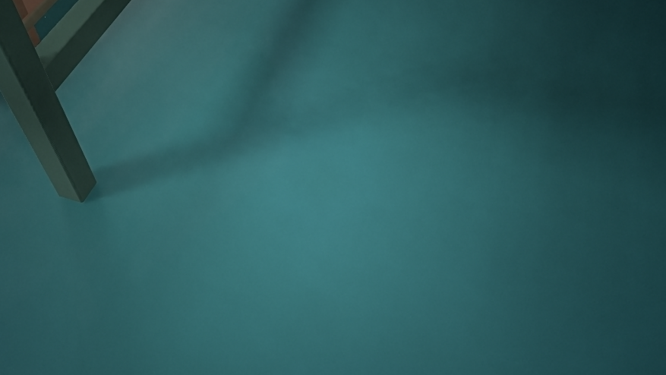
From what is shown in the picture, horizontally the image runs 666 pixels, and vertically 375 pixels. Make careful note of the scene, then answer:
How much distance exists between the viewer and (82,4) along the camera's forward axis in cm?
99.4

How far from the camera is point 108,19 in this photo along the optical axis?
40.40 inches

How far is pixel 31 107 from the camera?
89.9 centimetres

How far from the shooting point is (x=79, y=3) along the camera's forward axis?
99.5 centimetres

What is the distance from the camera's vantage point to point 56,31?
95.4 cm

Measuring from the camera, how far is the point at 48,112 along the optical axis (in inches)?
36.74

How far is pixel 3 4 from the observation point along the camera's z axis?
2.594 ft

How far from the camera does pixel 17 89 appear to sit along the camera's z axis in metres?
0.88

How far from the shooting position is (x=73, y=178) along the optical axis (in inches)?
41.01

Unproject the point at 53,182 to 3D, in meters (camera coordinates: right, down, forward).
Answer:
(-0.472, -0.009, 1.062)

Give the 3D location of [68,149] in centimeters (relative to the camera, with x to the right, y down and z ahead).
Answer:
(-42.3, -6.0, 100.8)
